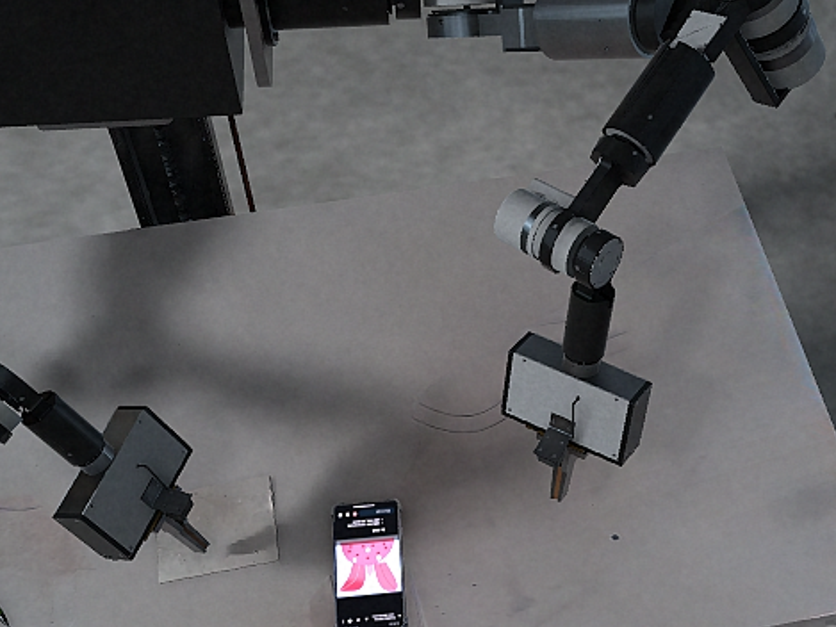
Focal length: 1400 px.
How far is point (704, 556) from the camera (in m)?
1.63
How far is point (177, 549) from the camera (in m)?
1.59
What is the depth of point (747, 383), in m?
1.77
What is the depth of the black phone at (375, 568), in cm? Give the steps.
Actual span ≈ 7.7 cm
Edge pixels: (333, 572), (402, 567)
Apparent span = √((402 − 333)² + (572 − 567)²) = 69 px
Depth = focal length × actual span ÷ apparent span = 1400 × 7.7 ÷ 69 = 156.2 cm
